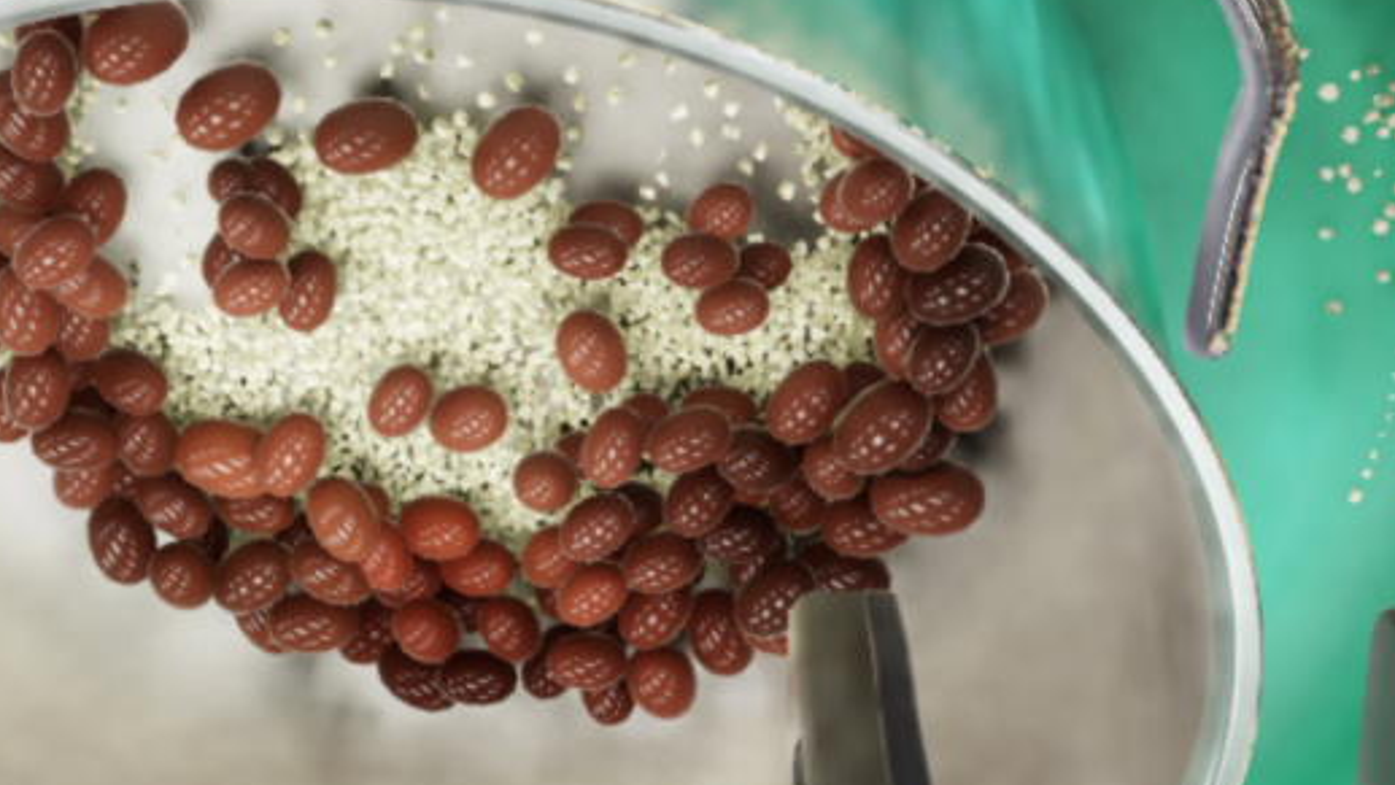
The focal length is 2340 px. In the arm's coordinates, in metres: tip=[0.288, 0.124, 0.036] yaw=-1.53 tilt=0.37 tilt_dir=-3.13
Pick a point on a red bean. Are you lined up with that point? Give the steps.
Red bean: pixel (44, 217)
Where the gripper would land: (1056, 315)
Error right in the picture ~ -0.088 m
Error up in the picture ~ 0.008 m
Picture right, in the arm's axes = (cos(yaw), sin(yaw)) = (cos(-1.53), sin(-1.53)) = (0.041, -0.999)
Picture up, in the arm's axes = (-sin(yaw), cos(yaw)) = (0.999, 0.041)
Move = error right * picture right + error up * picture up = -0.088 * (0.041, -0.999) + 0.008 * (0.999, 0.041) = (0.004, 0.088) m
New position = tip + move = (0.288, 0.124) + (0.004, 0.088) = (0.292, 0.212) m
Distance to move = sqrt(0.004**2 + 0.088**2) = 0.088 m
Lined up (within 0.02 m)? 0.088 >= 0.02, so no
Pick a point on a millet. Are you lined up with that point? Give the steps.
Millet: pixel (424, 273)
Where the gripper would land: (1056, 315)
Error right in the picture ~ -0.055 m
Error up in the picture ~ 0.001 m
Picture right, in the arm's axes = (cos(yaw), sin(yaw)) = (cos(-1.53), sin(-1.53)) = (0.041, -0.999)
Picture up, in the arm's axes = (-sin(yaw), cos(yaw)) = (0.999, 0.041)
Move = error right * picture right + error up * picture up = -0.055 * (0.041, -0.999) + 0.001 * (0.999, 0.041) = (-0.001, 0.055) m
New position = tip + move = (0.288, 0.124) + (-0.001, 0.055) = (0.287, 0.179) m
Distance to move = sqrt((-0.001)**2 + 0.055**2) = 0.055 m
Lined up (within 0.02 m)? 0.055 >= 0.02, so no
